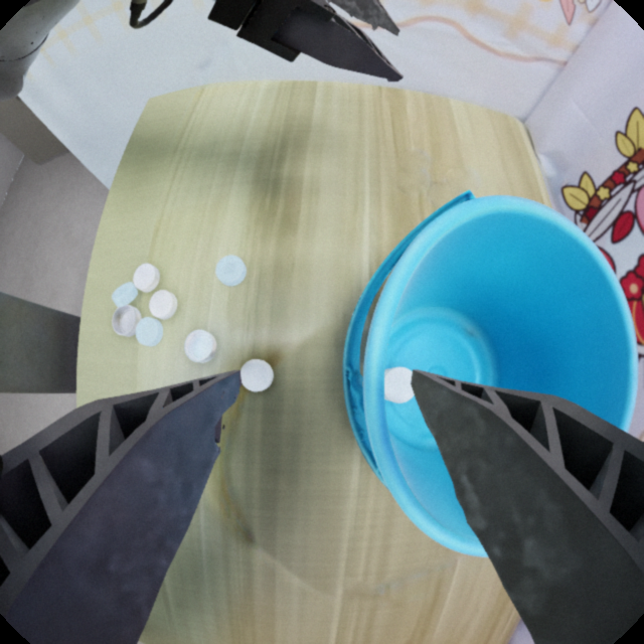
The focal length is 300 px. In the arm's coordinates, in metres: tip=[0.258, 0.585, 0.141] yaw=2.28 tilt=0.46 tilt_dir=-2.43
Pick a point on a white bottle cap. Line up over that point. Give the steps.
White bottle cap: pixel (259, 377)
Going straight down, the gripper lands at: (323, 376)
Offset right in the picture ≈ -0.063 m
Offset up in the picture ≈ -0.003 m
Picture right, in the arm's axes = (cos(yaw), sin(yaw)) = (cos(2.28), sin(2.28)) = (-0.651, 0.759)
Picture up, in the arm's axes = (-sin(yaw), cos(yaw)) = (-0.759, -0.651)
Move = offset right × picture right + offset up × picture up = -0.063 × (-0.651, 0.759) + (-0.003) × (-0.759, -0.651) = (0.043, -0.046) m
New position = tip + move = (0.258, 0.585) + (0.043, -0.046) = (0.301, 0.539) m
Length of the move = √(0.043² + (-0.046)²) = 0.063 m
Lined up before the move (within 0.02 m)? 0.063 ≥ 0.02, so no
